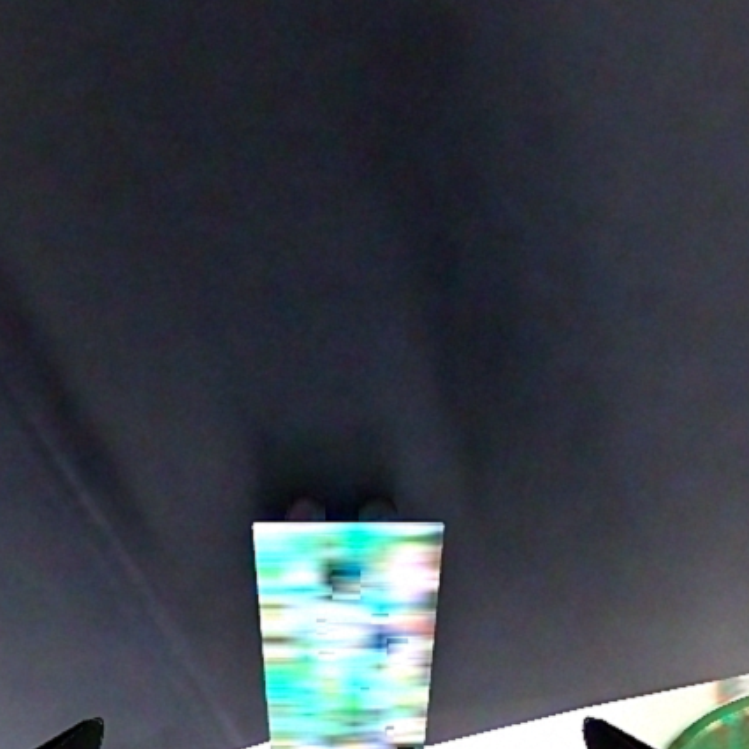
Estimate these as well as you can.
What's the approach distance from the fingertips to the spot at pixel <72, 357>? The spot at pixel <72, 357>: 0.6cm.
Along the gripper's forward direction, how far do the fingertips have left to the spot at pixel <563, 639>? 3.6cm more.
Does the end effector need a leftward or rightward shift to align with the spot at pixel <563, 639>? Right, I think.
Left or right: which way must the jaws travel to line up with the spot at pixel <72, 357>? The answer is left.
